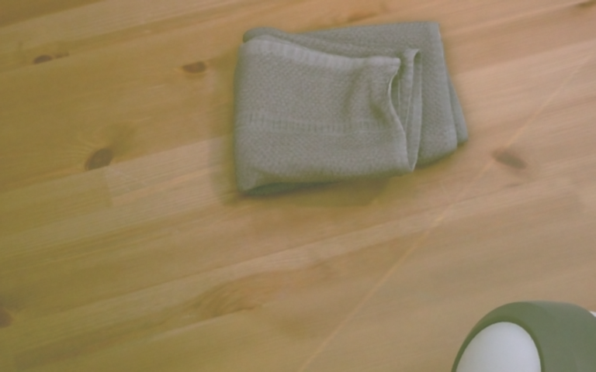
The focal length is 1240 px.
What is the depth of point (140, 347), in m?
1.146
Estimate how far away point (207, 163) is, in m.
1.234
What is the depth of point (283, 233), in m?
1.196
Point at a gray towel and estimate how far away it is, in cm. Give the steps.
Location: (302, 136)
Edge pixels: (233, 114), (453, 85)
Span in the image = sqrt((453 - 233)**2 + (114 - 85)**2) = 222 px
True span ~ 22.5 cm
Depth = focal length * true span / span in the image = 1240 * 22.5 / 222 = 125.7 cm
